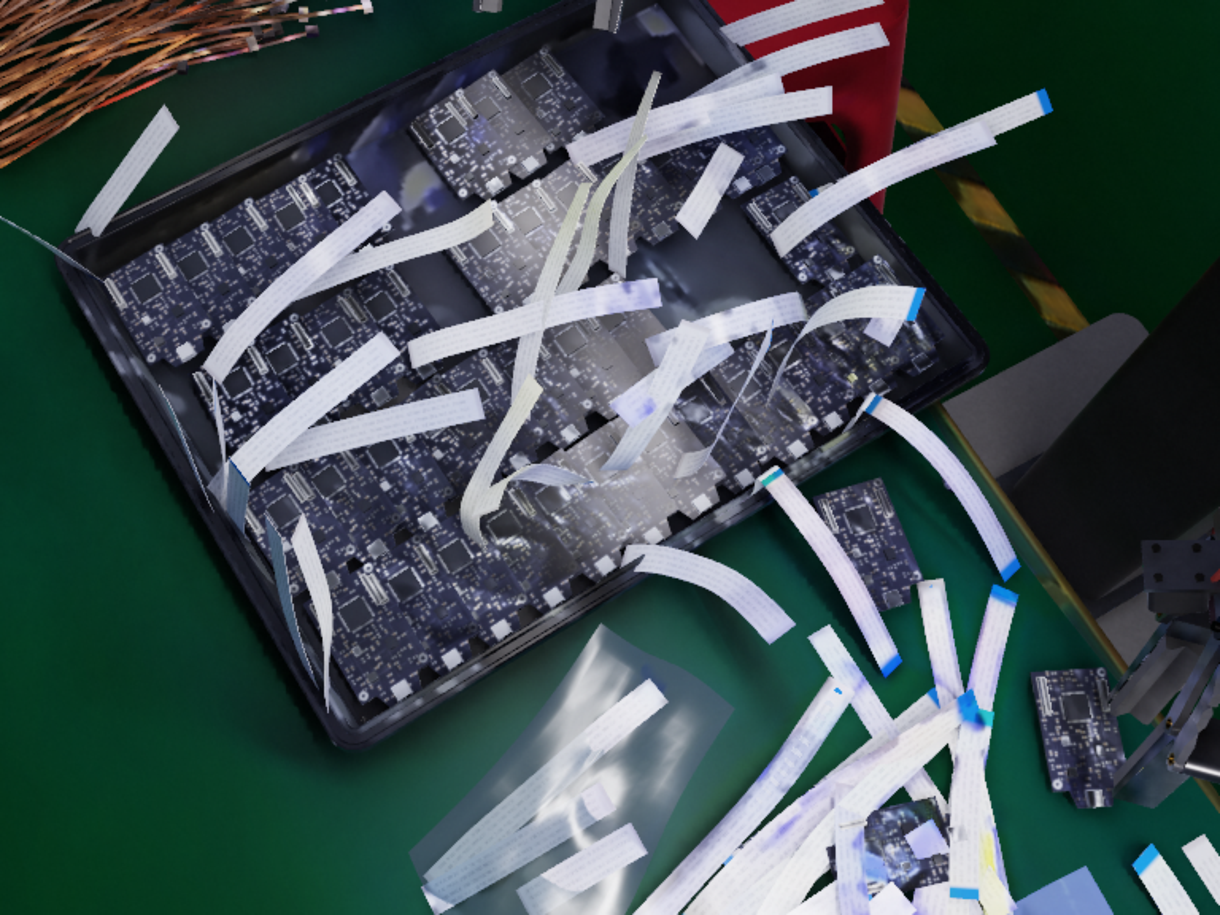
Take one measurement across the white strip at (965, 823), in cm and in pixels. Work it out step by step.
True size ≈ 7.4 cm
Edge pixels: (963, 899), (968, 751)
Size in pixels = √((968 − 963)² + (899 − 751)²) = 148 px
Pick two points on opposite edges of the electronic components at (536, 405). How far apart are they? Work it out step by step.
True size ≈ 34.5 cm
Edge pixels: (208, 489), (924, 308)
Size in pixels = √((924 − 208)² + (489 − 308)²) = 739 px
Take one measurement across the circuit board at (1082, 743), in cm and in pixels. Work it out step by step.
True size ≈ 7.0 cm
Edge pixels: (1069, 670), (1094, 806)
Size in pixels = √((1094 − 1069)² + (806 − 670)²) = 138 px
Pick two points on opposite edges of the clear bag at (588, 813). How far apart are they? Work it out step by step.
True size ≈ 9.0 cm
Edge pixels: (510, 747), (648, 864)
Size in pixels = √((648 − 510)² + (864 − 747)²) = 181 px
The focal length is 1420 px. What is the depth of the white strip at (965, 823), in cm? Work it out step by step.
Distance = focal length × true size ÷ size in pixels = 1420 × 7.4 ÷ 148 = 71.0 cm
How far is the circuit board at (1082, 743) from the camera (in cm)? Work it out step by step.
Distance = focal length × true size ÷ size in pixels = 1420 × 7.0 ÷ 138 = 72.0 cm
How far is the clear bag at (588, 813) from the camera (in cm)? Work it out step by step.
Distance = focal length × true size ÷ size in pixels = 1420 × 9.0 ÷ 181 = 70.6 cm
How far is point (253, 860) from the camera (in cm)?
69.4
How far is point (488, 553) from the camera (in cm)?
74.2
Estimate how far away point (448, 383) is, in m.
0.782
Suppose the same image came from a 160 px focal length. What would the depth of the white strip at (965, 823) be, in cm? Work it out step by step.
Distance = focal length × true size ÷ size in pixels = 160 × 7.4 ÷ 148 = 8.0 cm
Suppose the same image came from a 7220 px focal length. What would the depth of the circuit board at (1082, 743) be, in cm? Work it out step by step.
Distance = focal length × true size ÷ size in pixels = 7220 × 7.0 ÷ 138 = 366.2 cm
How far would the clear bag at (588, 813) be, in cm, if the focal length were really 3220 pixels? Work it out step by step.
Distance = focal length × true size ÷ size in pixels = 3220 × 9.0 ÷ 181 = 160.1 cm
